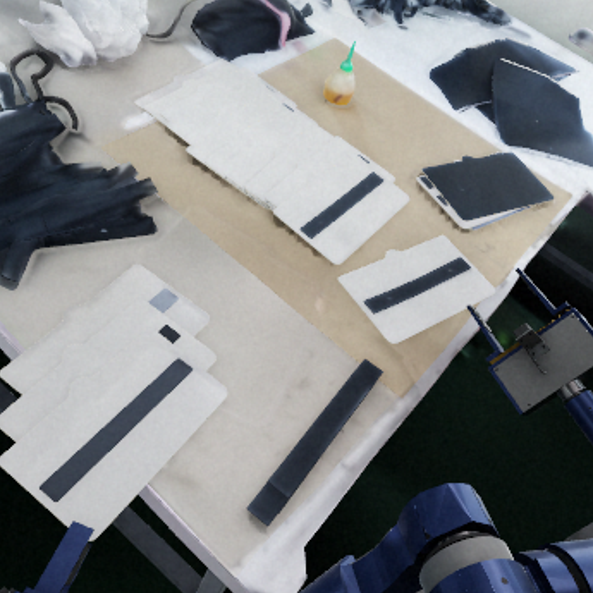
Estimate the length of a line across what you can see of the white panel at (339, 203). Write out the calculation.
Physical span ≈ 17.4 cm
Opposite edges: (312, 175), (371, 236)
Span in the image = √((371 - 312)² + (236 - 175)²) = 85 px
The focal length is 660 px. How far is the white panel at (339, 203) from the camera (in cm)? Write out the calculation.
Depth = focal length × physical span / span in the image = 660 × 17.4 / 85 = 135.1 cm
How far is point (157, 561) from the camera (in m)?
1.356
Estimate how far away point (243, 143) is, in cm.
132.7
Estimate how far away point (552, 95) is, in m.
1.726
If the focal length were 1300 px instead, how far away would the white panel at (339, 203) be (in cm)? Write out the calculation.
Depth = focal length × physical span / span in the image = 1300 × 17.4 / 85 = 266.1 cm
